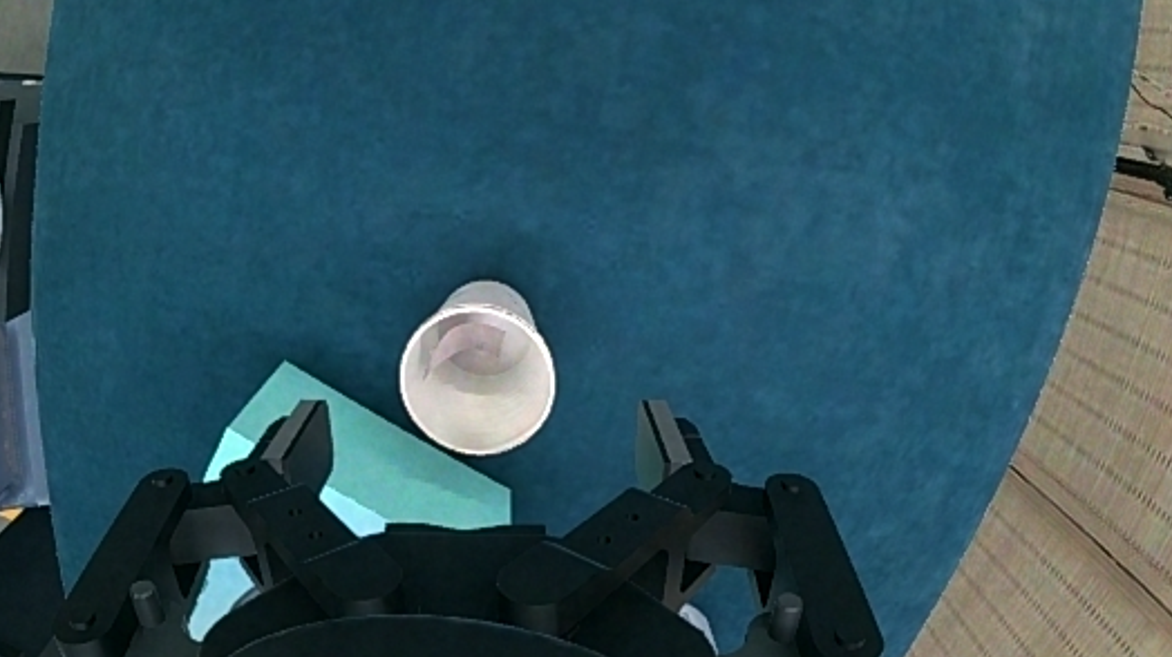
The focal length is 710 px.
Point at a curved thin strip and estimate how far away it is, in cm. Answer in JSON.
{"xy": [470, 340], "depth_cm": 39.1}
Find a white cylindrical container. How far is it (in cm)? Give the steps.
Location: (475, 414)
Edges: (428, 319), (537, 428)
Size in the image = sqrt((537 - 428)^2 + (428 - 319)^2) = 154 px
Actual size ≈ 7.3 cm
Depth = focal length * actual size / size in the image = 710 * 7.3 / 154 = 33.7 cm
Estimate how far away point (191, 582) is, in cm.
13.7
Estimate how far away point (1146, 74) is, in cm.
69.4
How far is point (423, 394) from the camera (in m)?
0.345
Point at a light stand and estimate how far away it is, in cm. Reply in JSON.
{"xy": [1170, 179], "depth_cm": 53.5}
